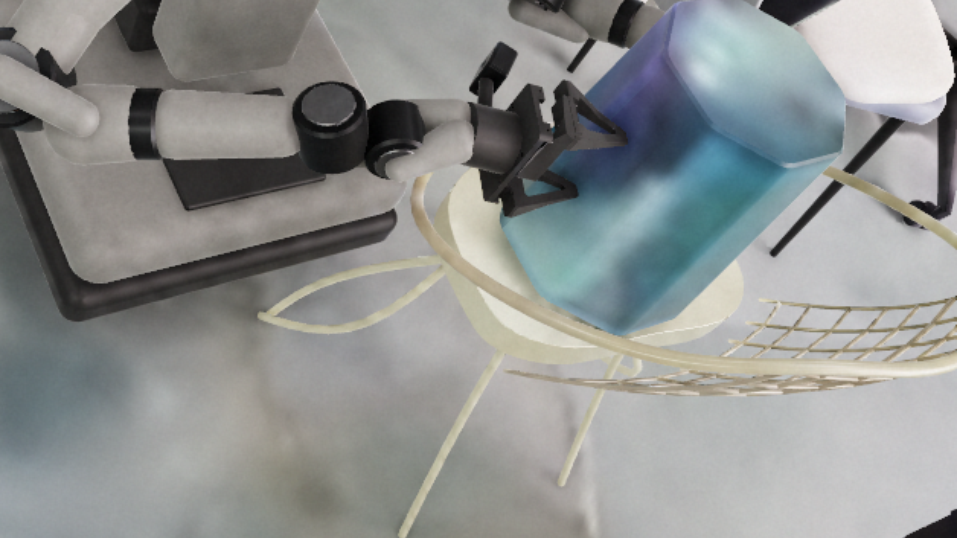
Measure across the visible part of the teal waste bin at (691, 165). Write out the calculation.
Physical size ≈ 35.2 cm
Opposite edges: (541, 296), (801, 36)
Size in pixels = sqrt((801 - 541)^2 + (296 - 36)^2) = 368 px
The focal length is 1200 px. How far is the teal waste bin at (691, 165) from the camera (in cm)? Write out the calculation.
Distance from the camera = focal length * physical size / size in pixels = 1200 * 35.2 / 368 = 114.8 cm
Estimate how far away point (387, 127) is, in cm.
103.7
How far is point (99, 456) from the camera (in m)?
1.44
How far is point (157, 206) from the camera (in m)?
1.43
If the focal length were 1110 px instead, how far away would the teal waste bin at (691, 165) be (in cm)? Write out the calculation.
Distance from the camera = focal length * physical size / size in pixels = 1110 * 35.2 / 368 = 106.2 cm
